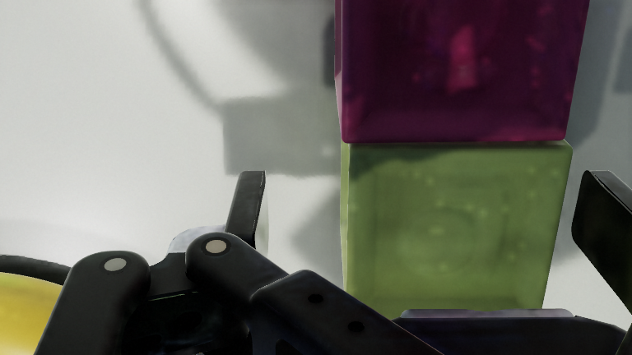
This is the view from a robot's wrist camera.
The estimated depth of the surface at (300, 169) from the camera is 203 millimetres.
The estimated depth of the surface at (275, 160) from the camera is 202 millimetres.
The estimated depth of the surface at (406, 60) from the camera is 136 millimetres.
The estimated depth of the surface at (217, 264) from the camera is 111 millimetres.
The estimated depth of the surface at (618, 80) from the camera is 190 millimetres.
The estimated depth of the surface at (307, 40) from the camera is 184 millimetres.
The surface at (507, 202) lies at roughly 151 millimetres from the camera.
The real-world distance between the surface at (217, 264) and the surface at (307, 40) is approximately 96 millimetres.
